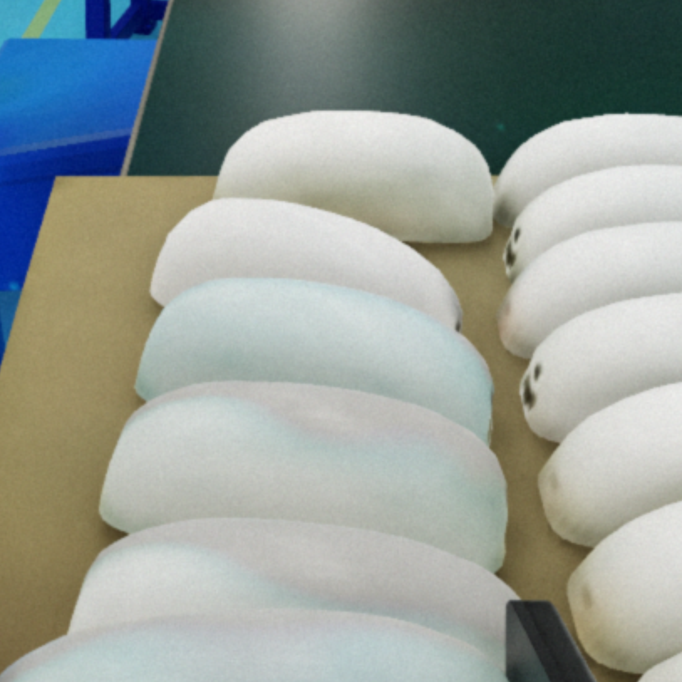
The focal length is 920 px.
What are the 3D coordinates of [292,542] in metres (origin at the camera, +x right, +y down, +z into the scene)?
(-0.009, 0.037, 0.172)

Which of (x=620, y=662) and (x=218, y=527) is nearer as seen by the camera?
(x=218, y=527)

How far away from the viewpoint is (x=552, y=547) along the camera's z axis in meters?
0.221

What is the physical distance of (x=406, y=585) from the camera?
0.168m

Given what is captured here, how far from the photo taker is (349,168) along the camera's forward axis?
289 millimetres

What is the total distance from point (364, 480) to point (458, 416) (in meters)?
0.040

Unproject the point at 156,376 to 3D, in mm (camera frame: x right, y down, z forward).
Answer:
(-48, 9, 238)

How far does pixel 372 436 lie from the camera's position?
19.4 cm

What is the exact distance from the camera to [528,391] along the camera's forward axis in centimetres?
25.0

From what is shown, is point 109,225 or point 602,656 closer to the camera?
point 602,656

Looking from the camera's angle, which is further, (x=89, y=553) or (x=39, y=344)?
(x=39, y=344)

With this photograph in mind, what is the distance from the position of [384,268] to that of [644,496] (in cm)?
8.3

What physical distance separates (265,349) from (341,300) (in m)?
0.022

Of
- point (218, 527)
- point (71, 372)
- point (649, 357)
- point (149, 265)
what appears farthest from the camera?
point (149, 265)

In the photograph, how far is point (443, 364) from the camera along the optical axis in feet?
0.722

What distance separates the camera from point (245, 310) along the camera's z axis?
0.223 m

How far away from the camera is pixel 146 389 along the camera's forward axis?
0.798 feet

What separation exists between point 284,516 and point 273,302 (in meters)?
0.052

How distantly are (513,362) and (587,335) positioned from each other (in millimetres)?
37

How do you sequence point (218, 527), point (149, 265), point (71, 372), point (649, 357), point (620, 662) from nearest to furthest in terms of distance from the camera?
point (218, 527) < point (620, 662) < point (649, 357) < point (71, 372) < point (149, 265)

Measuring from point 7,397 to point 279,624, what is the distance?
137mm

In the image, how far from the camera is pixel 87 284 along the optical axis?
0.930 feet

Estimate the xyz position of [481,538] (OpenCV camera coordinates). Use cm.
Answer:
(3.0, 4.3, 20.3)
